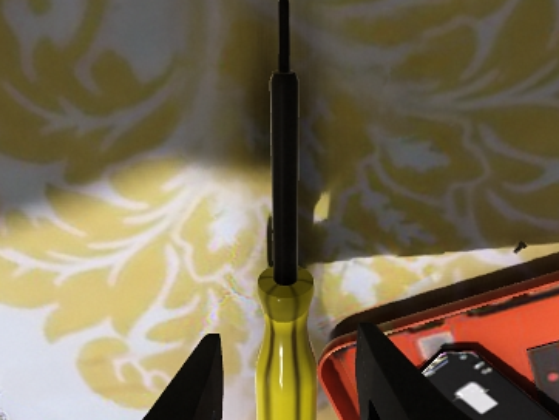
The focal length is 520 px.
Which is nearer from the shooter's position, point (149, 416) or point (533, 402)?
point (149, 416)

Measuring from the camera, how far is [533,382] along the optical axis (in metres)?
0.153

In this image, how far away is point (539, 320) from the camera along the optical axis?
142mm

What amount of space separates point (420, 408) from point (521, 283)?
0.069 m

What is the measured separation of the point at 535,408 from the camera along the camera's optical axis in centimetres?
15.2

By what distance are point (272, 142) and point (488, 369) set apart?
89mm

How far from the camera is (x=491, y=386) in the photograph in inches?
5.85

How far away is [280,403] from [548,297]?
7.4 cm

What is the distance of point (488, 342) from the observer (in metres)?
0.145

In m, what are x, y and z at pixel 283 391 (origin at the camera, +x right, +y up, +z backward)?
(0.001, -0.044, -0.133)

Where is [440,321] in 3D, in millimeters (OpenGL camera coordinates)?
(43, -29, -142)

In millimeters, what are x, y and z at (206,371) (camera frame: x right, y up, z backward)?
(-13, -28, -94)

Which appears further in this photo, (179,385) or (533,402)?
(533,402)

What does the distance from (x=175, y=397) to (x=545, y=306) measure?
0.332ft

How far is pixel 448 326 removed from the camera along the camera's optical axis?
142 millimetres

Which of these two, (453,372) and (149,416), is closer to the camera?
(149,416)

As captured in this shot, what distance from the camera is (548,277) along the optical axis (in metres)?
0.130

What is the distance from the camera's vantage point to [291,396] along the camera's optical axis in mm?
133

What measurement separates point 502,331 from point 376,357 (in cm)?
6.7

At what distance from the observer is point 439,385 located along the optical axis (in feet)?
0.489

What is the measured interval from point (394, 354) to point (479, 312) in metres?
0.057
